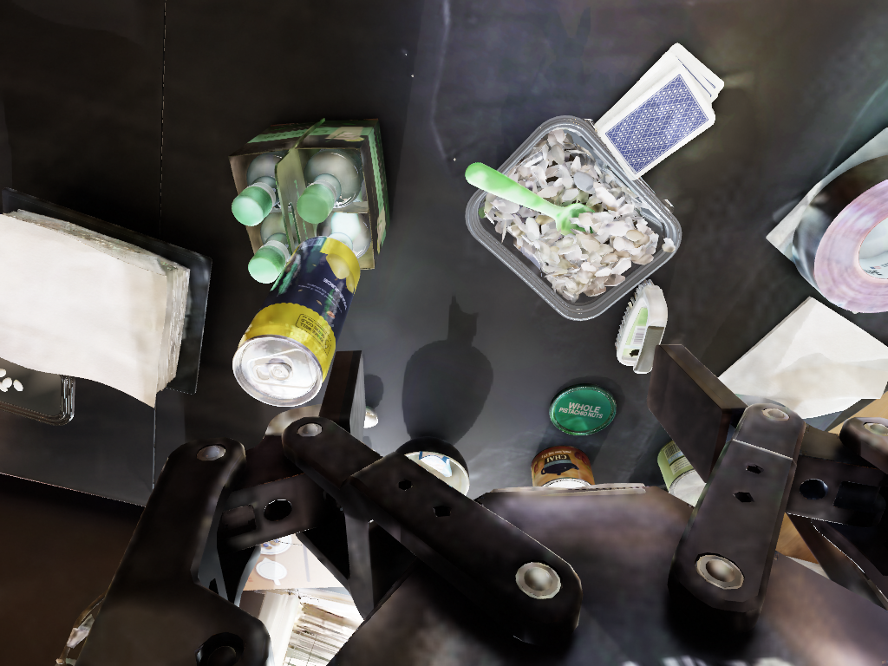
How far does the arm still need to advance before the fingertips are even with the surface at <388, 52>?
=> 417 mm
gripper pushed 200 mm where it points... still short of the surface at <499, 29>? Answer yes or no.
=> yes
Going 900 mm along the direction the fingers point: short of the surface at <564, 137> still? Answer yes or no.
=> no
Work out how far left or right the surface at <564, 137> is from the claw.
=> right: 117 mm
Is the surface at <388, 52> left or right of the gripper, and by how much?
=> left: 42 mm
Figure out if the end effector must move up or down in its own image frame to point at the surface at <499, 29>.
=> up
